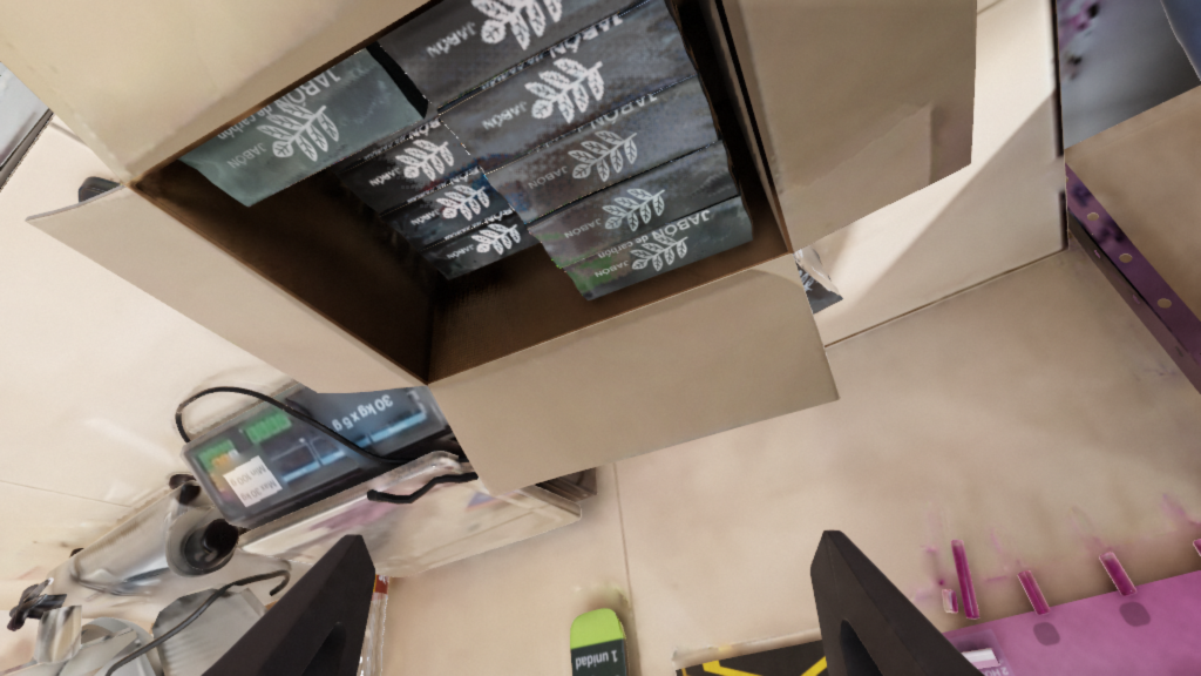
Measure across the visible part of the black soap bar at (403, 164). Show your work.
Physical size ≈ 3.5 cm
Edge pixels: (392, 142), (419, 194)
Apparent size = √((419 − 392)² + (194 − 142)²) = 59 px
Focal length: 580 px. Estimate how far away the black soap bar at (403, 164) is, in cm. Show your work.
Distance = focal length × physical size / apparent size = 580 × 3.5 / 59 = 34.4 cm
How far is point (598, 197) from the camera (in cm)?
28.0
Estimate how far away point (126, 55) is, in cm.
20.3
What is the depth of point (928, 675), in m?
0.077
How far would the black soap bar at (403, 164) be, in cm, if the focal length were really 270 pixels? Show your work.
Distance = focal length × physical size / apparent size = 270 × 3.5 / 59 = 16.0 cm
